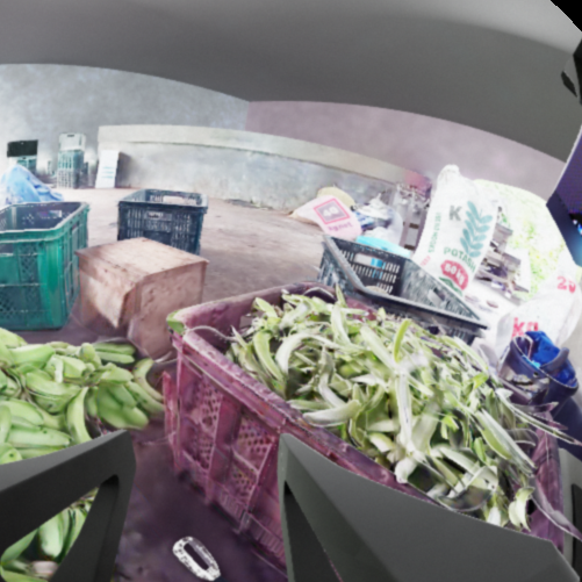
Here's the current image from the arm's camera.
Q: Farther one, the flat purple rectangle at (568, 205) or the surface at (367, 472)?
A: The surface at (367, 472).
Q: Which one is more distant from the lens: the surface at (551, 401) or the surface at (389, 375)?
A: The surface at (551, 401).
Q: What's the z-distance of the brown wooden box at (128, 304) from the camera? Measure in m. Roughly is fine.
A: 0.64 m.
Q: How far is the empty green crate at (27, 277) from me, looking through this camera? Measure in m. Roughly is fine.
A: 0.61 m.
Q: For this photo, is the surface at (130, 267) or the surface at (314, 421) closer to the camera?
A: The surface at (314, 421).
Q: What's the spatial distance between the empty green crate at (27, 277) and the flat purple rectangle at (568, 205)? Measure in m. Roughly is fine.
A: 0.94 m.
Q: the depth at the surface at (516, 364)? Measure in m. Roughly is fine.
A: 0.65 m.
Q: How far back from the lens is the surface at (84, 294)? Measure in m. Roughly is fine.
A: 0.70 m.
